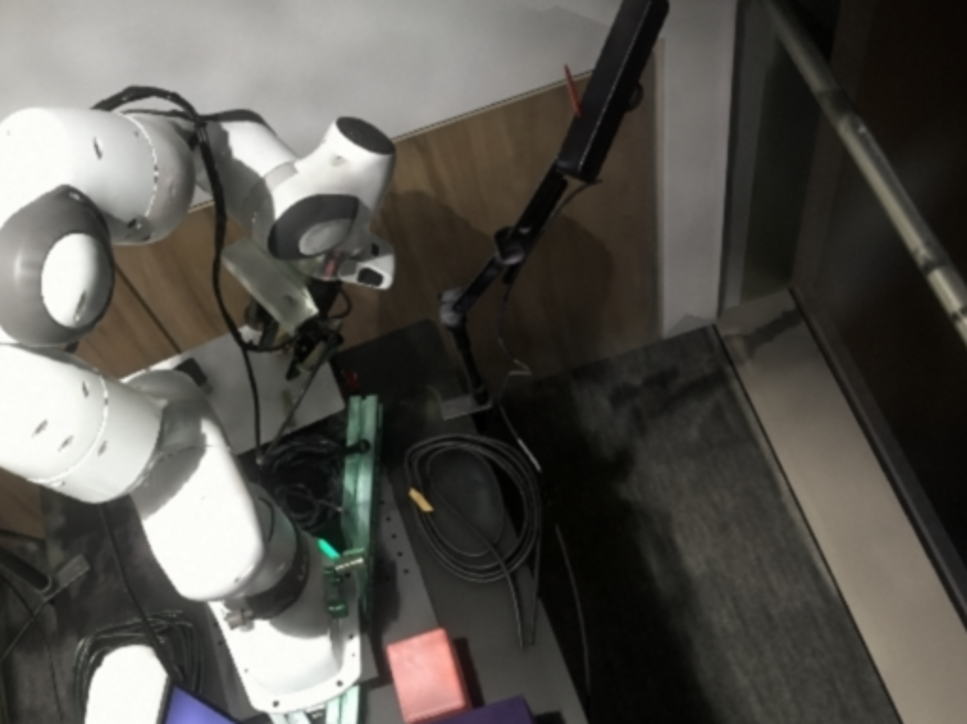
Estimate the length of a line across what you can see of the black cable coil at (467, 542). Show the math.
Physical size ≈ 14.6 cm
Endpoints: (427, 549), (542, 531)
Size in pixels = √((542 − 427)² + (549 − 531)²) = 116 px
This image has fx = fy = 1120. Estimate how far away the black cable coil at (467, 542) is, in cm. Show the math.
Depth = focal length × physical size / size in pixels = 1120 × 14.6 / 116 = 141.0 cm
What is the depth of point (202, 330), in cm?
206.3
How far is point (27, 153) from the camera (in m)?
0.857
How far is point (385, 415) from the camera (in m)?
1.533
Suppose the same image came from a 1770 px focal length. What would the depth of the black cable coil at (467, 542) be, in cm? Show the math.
Depth = focal length × physical size / size in pixels = 1770 × 14.6 / 116 = 222.8 cm
